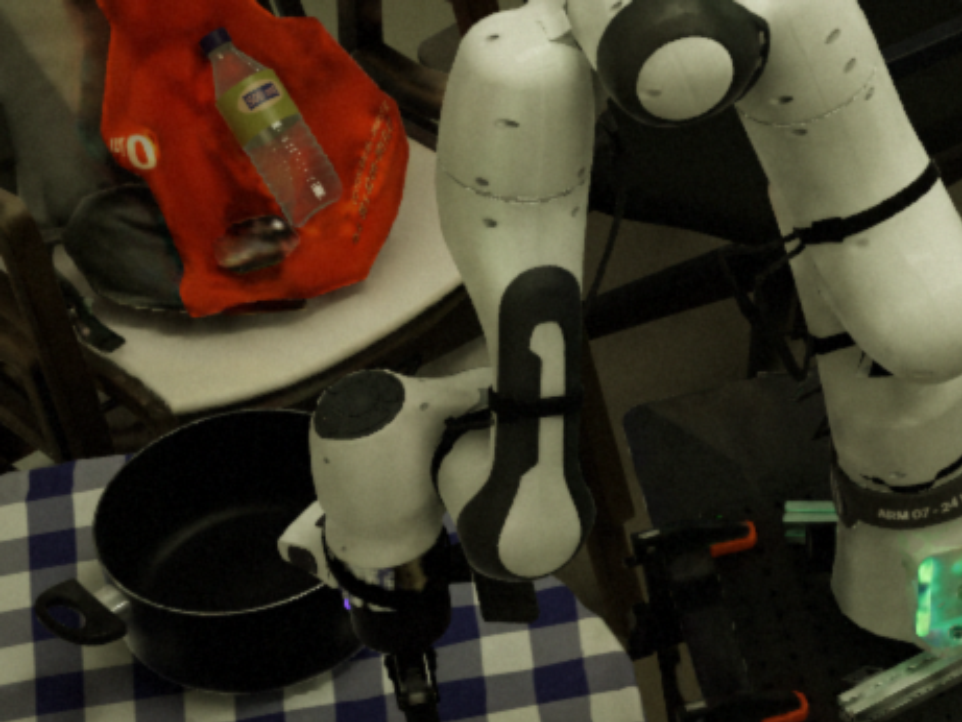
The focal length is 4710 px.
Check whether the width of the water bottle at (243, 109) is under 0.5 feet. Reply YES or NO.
YES
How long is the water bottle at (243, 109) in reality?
The maximum extent of the water bottle at (243, 109) is roughly 0.7 feet.
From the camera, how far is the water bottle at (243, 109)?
The water bottle at (243, 109) is at a depth of 14.7 feet.
